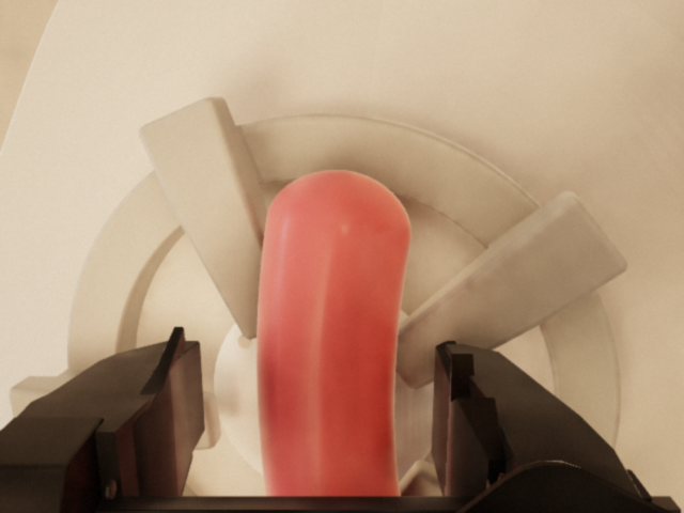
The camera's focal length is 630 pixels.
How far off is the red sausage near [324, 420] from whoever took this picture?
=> Somewhere near 10.8 cm.
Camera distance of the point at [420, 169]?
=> Close to 12.8 cm.
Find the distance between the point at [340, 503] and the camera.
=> That's 8.3 cm.
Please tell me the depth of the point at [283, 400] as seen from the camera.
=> Roughly 10.9 cm.
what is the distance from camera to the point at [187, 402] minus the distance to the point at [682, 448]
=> Something like -2.9 cm.
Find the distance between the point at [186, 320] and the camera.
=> About 15.6 cm.
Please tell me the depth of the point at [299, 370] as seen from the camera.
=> Around 10.7 cm.
